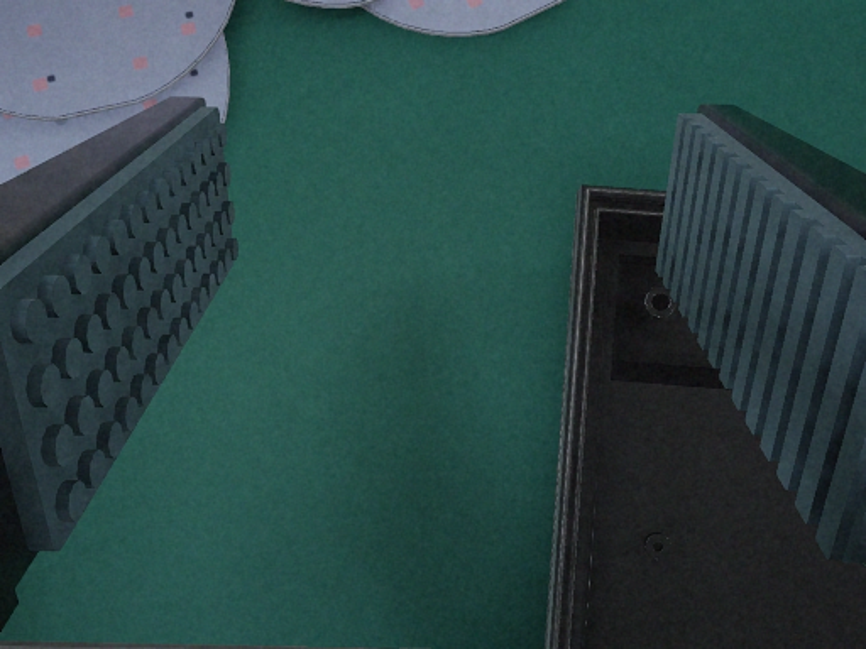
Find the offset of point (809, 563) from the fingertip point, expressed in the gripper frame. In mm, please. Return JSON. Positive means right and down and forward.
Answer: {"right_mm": 83, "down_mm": 99, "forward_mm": 34}
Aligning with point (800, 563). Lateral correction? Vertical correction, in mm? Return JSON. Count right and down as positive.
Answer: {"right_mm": 81, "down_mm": 99}
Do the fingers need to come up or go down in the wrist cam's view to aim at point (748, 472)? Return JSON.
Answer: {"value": "down"}
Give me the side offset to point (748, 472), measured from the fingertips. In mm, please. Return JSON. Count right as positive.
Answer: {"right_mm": 70}
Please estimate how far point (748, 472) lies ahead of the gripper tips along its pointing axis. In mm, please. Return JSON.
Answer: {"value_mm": 44}
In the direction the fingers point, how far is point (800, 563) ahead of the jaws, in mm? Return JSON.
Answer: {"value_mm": 34}
